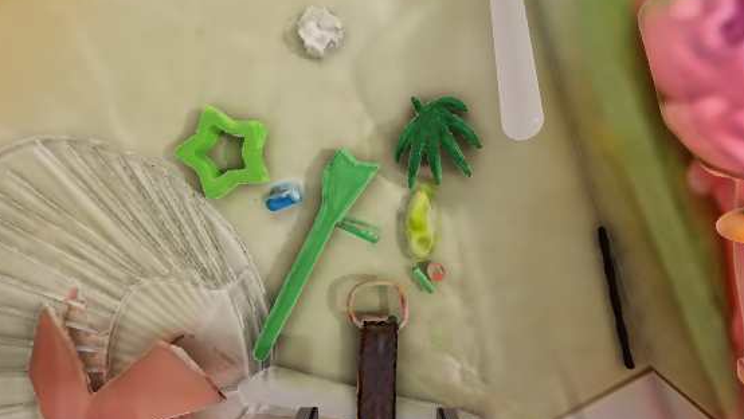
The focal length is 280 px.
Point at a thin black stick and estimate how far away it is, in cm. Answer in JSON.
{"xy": [605, 253], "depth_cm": 15.3}
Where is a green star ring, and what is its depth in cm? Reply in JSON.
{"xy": [253, 164], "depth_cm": 14.6}
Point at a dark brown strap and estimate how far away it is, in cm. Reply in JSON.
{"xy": [378, 347], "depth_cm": 15.1}
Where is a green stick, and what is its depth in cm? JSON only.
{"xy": [343, 195], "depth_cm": 14.7}
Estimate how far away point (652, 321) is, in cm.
14.9
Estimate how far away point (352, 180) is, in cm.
14.6
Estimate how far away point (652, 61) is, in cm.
10.9
